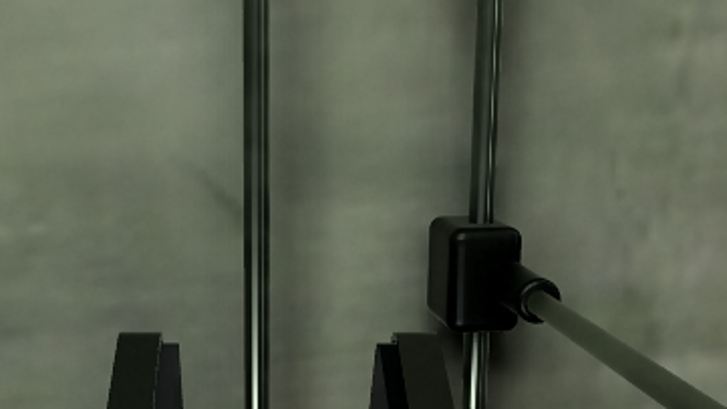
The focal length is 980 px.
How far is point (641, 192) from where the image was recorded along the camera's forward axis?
16.9cm

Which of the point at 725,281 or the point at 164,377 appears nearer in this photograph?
the point at 164,377

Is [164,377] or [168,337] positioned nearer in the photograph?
[164,377]

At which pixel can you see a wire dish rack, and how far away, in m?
(480,244), 0.145 m

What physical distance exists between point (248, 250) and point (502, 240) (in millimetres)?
38

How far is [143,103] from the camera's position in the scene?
14.9 centimetres

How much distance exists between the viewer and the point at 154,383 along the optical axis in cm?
10.7

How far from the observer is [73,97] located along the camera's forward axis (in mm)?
147

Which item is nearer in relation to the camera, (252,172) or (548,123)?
(252,172)

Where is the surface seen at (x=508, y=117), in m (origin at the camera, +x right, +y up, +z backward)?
(0.023, 0.014, -0.162)

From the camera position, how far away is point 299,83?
0.15 meters

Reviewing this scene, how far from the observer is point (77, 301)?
0.15 metres

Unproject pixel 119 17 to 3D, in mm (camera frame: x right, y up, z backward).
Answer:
(-37, 29, -146)

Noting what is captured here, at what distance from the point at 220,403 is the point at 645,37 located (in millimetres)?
91

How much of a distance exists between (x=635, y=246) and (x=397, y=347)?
6.9cm

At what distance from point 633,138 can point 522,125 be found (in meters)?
0.02

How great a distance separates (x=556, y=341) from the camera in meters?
0.17

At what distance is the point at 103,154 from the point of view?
0.489 ft
